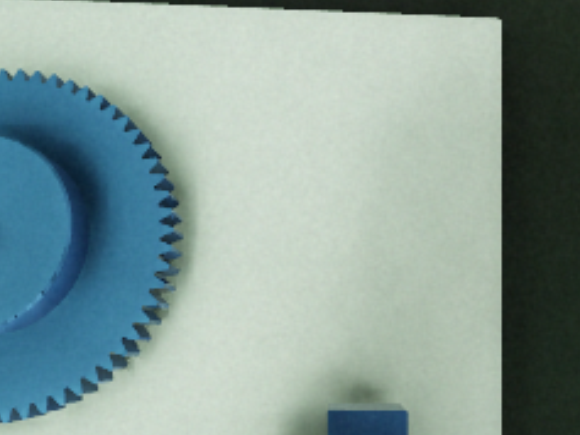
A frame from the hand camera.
From the lens, the large blue gear located at (x=28, y=238) is about 13.9 centimeters away.
The spot at (x=449, y=69) has a depth from the camera of 16.0 centimeters.
The spot at (x=382, y=23) lies at roughly 16.2 centimeters from the camera.
